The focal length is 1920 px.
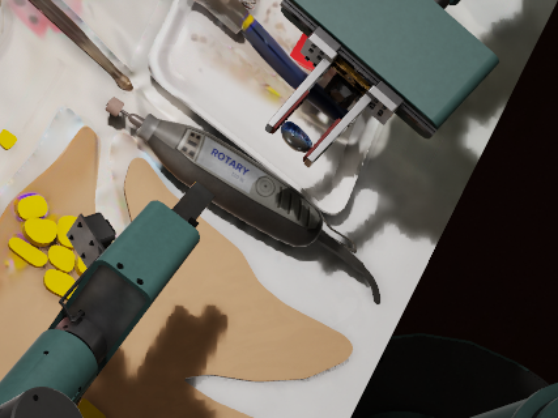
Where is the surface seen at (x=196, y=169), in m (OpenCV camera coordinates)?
(-0.065, -0.032, 1.528)

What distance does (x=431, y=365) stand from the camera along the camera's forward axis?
6.989ft

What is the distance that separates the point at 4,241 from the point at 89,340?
248 millimetres

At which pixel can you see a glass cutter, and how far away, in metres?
(80, 35), 1.558 metres

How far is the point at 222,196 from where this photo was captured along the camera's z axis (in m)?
1.536

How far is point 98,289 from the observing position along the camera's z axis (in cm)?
125.6

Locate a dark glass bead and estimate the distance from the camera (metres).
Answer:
(301, 136), 1.424 metres

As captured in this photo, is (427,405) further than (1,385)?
Yes

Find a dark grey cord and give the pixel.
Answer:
[346,254]

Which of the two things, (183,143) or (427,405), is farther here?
(427,405)

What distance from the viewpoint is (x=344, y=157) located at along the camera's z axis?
1612mm

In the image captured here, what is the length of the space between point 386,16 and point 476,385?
78.9 cm

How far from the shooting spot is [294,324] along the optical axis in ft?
5.107

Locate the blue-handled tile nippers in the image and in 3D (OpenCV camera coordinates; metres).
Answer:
(245, 21), at (-0.028, -0.155, 1.590)

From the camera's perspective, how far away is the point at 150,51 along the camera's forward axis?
1.565 m

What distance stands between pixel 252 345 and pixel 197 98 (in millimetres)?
208

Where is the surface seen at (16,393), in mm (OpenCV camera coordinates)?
(-166, 117, 1217)

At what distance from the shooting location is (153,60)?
156.3 cm

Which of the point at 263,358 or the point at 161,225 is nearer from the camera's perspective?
the point at 161,225

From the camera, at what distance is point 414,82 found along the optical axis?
1.437m

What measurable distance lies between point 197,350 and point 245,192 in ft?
0.430
